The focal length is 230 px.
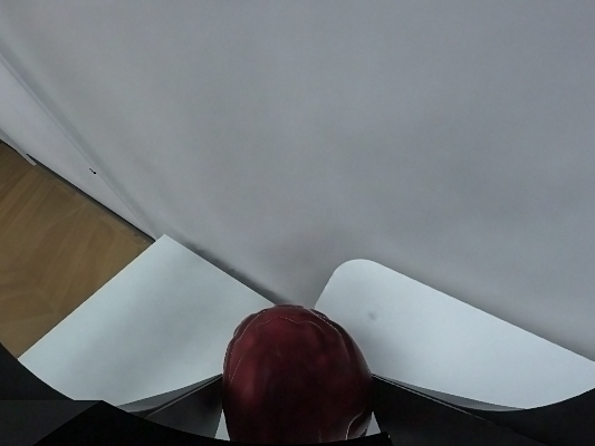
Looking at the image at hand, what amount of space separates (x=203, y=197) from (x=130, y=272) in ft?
1.10

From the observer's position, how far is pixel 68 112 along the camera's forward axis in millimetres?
418

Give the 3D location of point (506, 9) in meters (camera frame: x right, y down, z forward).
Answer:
(0.076, -0.078, 0.089)

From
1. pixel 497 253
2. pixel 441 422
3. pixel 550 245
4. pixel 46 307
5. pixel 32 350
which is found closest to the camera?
pixel 441 422

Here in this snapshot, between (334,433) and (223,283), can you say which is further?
(223,283)

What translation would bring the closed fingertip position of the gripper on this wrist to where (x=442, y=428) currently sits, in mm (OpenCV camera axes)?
(41, -23, -49)

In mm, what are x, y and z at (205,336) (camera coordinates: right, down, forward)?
(-178, 216, 425)

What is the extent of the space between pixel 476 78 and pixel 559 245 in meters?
0.11

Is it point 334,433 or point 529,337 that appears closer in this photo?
point 334,433

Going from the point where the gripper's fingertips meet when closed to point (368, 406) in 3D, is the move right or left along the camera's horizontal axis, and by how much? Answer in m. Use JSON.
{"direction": "right", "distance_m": 0.032}

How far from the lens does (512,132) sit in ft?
0.37

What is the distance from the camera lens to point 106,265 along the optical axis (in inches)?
41.56

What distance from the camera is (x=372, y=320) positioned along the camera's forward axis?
0.573 feet

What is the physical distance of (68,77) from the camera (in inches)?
12.43

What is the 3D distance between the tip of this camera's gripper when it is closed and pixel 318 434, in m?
0.03

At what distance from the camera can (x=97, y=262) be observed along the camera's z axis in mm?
1069

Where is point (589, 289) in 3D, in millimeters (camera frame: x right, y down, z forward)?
(169, 39, 145)

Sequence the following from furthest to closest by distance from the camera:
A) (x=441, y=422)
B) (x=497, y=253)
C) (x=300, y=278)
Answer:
(x=300, y=278) > (x=497, y=253) > (x=441, y=422)

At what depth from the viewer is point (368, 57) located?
0.392 feet

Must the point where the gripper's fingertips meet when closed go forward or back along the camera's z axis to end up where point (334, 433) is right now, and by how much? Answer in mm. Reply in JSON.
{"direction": "back", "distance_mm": 29}

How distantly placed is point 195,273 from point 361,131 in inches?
19.22

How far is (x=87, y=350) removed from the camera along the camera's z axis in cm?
41.0

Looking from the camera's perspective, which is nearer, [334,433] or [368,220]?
[334,433]

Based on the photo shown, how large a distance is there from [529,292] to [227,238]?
1.277 feet

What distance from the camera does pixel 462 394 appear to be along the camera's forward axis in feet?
0.48

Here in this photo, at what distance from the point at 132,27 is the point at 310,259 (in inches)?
11.46

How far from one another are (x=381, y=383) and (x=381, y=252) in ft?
0.44
